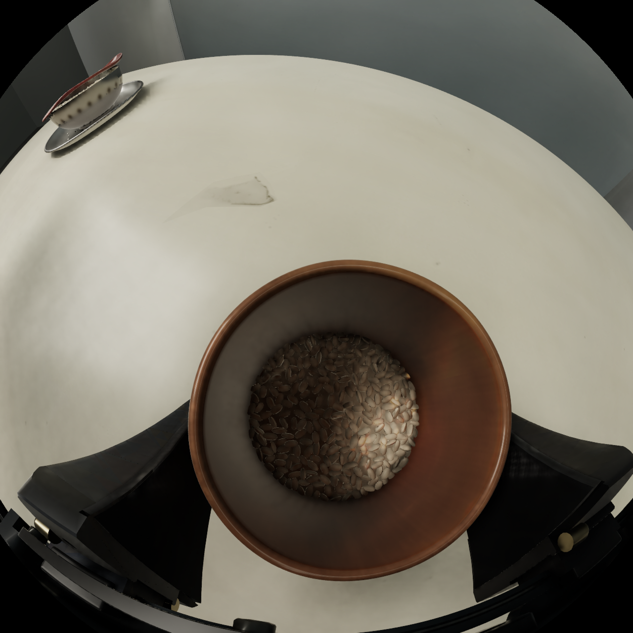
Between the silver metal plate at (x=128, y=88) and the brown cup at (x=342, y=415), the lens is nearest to the brown cup.
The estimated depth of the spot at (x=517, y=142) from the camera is 9 inches.
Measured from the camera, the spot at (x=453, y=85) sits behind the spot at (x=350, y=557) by 14 inches.
